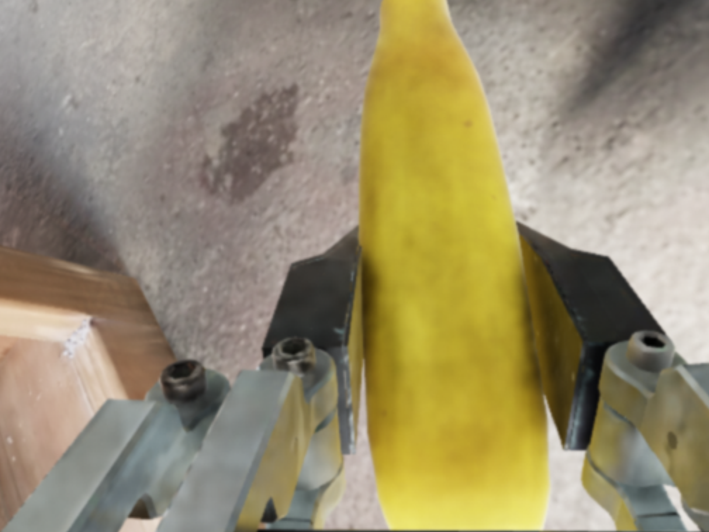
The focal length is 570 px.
am i right that the yellow handled chisel at x=418, y=140 is further from camera than the spot at pixel x=487, y=85
(Y/N) Answer: N
The spot at pixel x=234, y=285 is how far from the camera, in inches? Answer: 17.2 in
which of the spot at pixel x=259, y=332 and the spot at pixel x=391, y=142 does the camera see from farther away Answer: The spot at pixel x=259, y=332
What's the depth of the spot at pixel x=346, y=237 in this frame, in inches? Answer: 4.7 in
Give me the direct distance from the spot at pixel x=259, y=332 to the yellow handled chisel at x=418, y=140. Use inches. Answer: 12.4 in
What is the direct line distance between the spot at pixel x=346, y=237 and the spot at pixel x=234, y=285, in inches? Answer: 13.0 in
Is the spot at pixel x=445, y=528 farther from the camera than the spot at pixel x=598, y=245, or is it the other way around? Answer: The spot at pixel x=598, y=245
